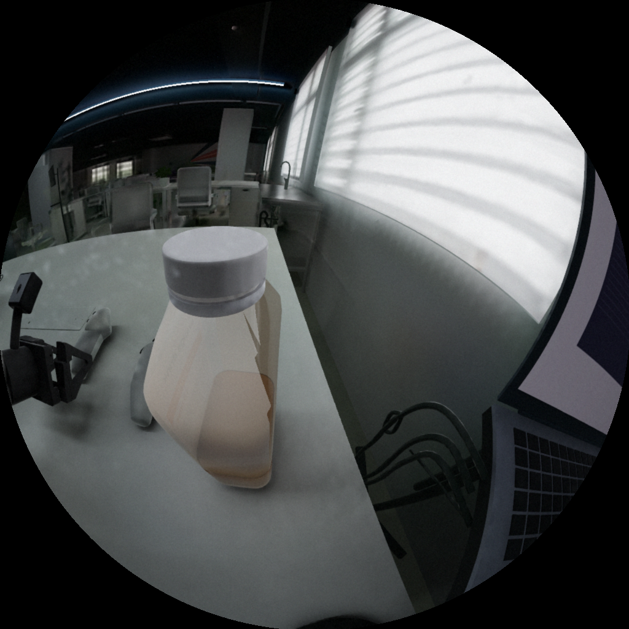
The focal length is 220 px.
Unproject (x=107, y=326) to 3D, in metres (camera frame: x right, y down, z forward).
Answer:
(-0.337, 0.020, 0.241)

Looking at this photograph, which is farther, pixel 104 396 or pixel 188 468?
pixel 104 396

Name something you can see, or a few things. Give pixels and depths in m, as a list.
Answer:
- handheld controller (88, 340): 0.202 m

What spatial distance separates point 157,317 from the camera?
1.058ft

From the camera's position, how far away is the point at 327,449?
0.214 metres

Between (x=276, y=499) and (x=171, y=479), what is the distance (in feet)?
0.363

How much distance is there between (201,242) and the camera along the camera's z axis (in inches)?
2.67

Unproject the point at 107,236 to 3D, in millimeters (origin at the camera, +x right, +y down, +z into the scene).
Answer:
(-898, -337, 595)

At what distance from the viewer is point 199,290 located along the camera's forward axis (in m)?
0.061

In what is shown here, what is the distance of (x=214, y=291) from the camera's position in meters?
0.063

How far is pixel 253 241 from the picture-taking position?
7.5 cm

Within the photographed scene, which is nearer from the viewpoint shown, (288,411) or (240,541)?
(240,541)

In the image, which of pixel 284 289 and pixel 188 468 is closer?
pixel 188 468

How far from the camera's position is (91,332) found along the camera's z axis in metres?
0.212

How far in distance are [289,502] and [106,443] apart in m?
0.222

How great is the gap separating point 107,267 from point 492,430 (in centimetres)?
82.7

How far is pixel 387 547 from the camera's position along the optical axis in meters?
0.120

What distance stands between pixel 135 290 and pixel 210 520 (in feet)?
1.505
